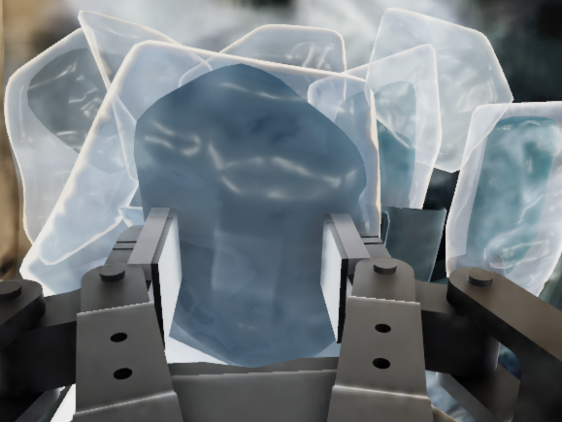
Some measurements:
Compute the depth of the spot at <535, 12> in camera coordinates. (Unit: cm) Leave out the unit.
26.5
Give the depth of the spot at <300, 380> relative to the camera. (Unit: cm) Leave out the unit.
8.4
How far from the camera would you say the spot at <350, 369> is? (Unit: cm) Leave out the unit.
7.7
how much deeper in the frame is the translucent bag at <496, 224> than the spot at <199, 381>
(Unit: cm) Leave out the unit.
16.0
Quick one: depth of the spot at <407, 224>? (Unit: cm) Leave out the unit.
24.1
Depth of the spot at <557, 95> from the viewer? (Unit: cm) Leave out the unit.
26.8
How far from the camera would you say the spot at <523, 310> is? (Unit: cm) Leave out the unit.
10.1
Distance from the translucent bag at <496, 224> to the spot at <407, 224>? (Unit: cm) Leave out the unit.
4.0
